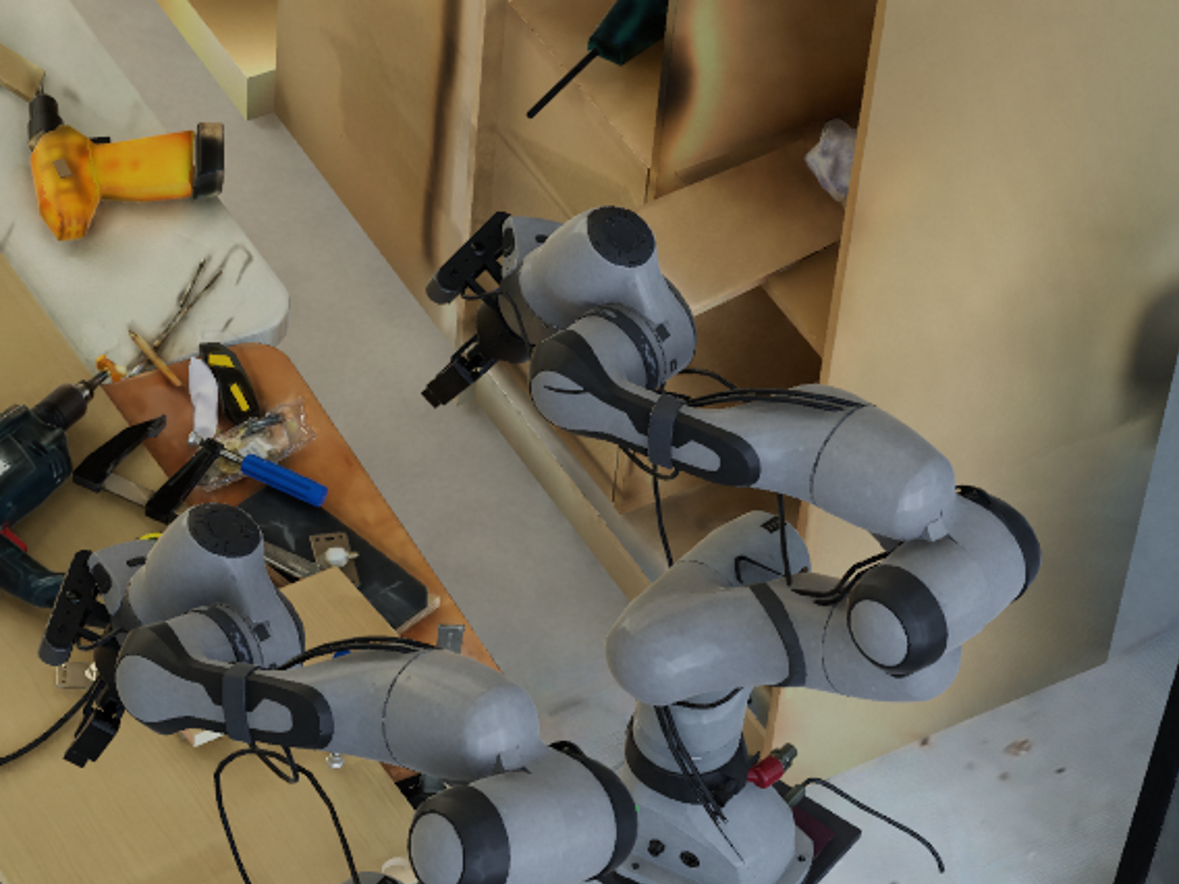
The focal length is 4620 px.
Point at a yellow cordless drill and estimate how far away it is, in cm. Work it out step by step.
Pixel: (133, 169)
Opposite edges: (31, 161), (223, 161)
Apparent size = 223 - 31 = 192 px
True size ≈ 22.1 cm
Distance = focal length * true size / apparent size = 4620 * 22.1 / 192 = 531.8 cm
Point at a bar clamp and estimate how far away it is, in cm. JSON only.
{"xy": [169, 509], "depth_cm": 500.4}
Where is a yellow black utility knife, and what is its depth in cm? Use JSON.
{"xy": [248, 407], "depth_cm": 514.6}
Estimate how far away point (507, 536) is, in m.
6.178
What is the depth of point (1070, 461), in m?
5.749
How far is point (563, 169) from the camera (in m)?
5.841
